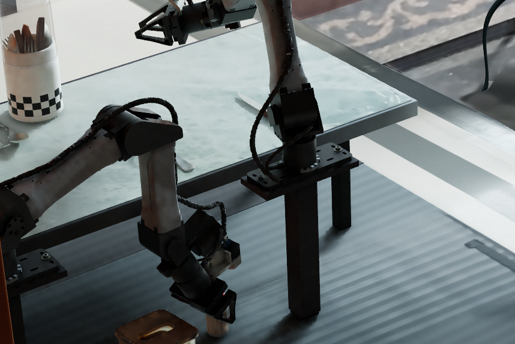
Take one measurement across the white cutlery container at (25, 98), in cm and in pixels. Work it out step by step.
True size ≈ 10.9 cm
Edge pixels: (6, 92), (61, 86)
Size in the image = √((61 − 6)² + (92 − 86)²) = 55 px
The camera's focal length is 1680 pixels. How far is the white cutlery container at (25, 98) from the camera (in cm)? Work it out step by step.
Distance = focal length × true size / size in the image = 1680 × 10.9 / 55 = 332.9 cm
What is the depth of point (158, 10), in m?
3.388
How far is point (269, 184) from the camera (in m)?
3.039
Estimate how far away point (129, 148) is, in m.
2.838
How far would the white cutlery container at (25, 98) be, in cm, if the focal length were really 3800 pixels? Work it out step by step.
Distance = focal length × true size / size in the image = 3800 × 10.9 / 55 = 753.1 cm
